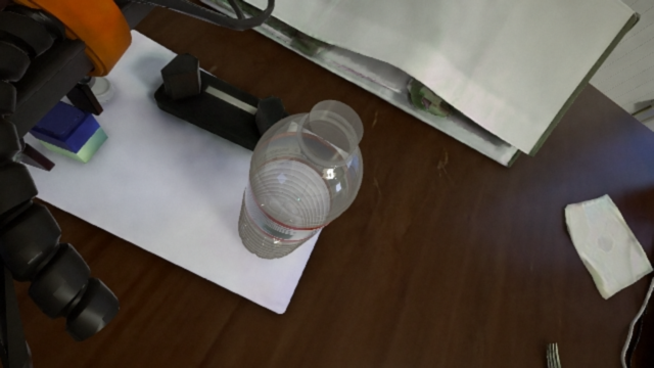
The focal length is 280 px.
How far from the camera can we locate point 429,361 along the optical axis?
295mm

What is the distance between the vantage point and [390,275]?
31.7 cm

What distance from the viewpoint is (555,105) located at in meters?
0.385

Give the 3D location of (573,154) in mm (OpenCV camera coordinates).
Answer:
(479, -57, 537)

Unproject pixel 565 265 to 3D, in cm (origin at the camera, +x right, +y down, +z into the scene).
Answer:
(35.9, 12.2, 41.6)

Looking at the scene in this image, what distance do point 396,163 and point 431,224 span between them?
0.307 feet

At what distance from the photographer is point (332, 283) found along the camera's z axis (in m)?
0.292

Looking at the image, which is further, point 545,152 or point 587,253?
point 545,152

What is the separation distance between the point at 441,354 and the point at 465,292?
7.9 cm

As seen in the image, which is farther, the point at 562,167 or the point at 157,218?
the point at 562,167

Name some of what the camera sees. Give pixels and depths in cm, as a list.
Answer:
- white napkin [624, 254]: 47.2 cm
- water bottle [323, 147]: 11.3 cm

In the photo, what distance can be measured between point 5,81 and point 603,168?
31.42 inches

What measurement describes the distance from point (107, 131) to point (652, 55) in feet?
5.464

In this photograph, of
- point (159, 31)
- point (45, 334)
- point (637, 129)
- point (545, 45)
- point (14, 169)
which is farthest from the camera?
point (637, 129)

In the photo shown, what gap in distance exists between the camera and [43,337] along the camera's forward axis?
8.15 inches

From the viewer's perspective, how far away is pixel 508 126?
0.391 metres

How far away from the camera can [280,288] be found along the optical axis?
266 mm

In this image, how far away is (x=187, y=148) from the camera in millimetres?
288
